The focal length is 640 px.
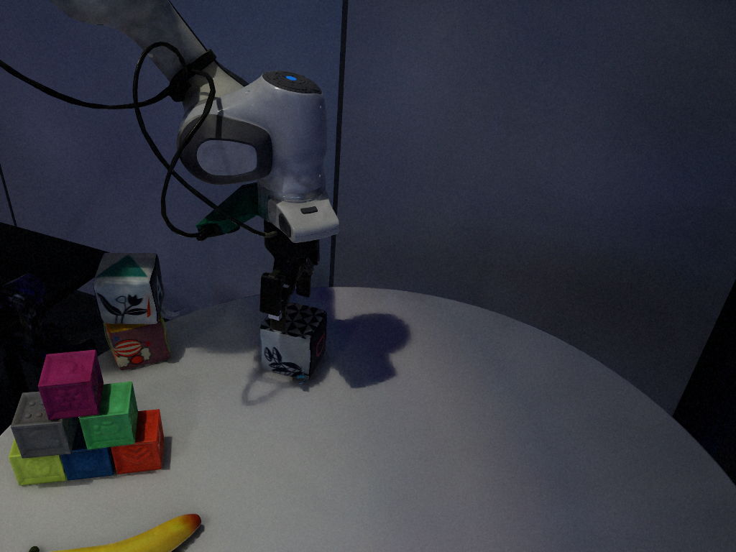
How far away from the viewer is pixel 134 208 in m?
2.000

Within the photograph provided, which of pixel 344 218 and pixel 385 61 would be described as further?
pixel 344 218

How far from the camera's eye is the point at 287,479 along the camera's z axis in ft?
2.654

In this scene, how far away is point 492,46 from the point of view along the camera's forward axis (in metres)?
1.359

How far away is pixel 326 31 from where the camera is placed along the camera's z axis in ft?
4.850

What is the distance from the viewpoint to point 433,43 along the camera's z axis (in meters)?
1.403

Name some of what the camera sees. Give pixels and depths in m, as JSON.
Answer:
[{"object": "green block", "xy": [111, 415], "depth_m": 0.737}, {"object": "red-orange block", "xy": [150, 445], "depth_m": 0.785}, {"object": "grey block", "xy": [51, 437], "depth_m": 0.734}, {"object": "white block", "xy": [134, 288], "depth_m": 0.878}, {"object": "magenta block", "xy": [80, 380], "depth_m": 0.705}]

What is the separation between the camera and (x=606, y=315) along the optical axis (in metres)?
1.578

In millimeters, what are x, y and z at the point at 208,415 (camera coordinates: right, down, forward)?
(-223, 195, 888)

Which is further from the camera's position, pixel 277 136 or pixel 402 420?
pixel 402 420

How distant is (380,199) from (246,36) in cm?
51.9

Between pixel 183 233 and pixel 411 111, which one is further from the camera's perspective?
pixel 411 111

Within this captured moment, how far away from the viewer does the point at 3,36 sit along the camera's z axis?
184.5cm

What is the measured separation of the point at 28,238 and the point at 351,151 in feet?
2.551

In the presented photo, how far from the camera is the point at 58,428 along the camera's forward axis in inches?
28.73

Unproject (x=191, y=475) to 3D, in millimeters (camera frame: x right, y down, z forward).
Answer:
(-223, 252, 803)

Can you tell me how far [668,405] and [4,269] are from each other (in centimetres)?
154.1

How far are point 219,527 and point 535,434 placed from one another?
0.446 metres
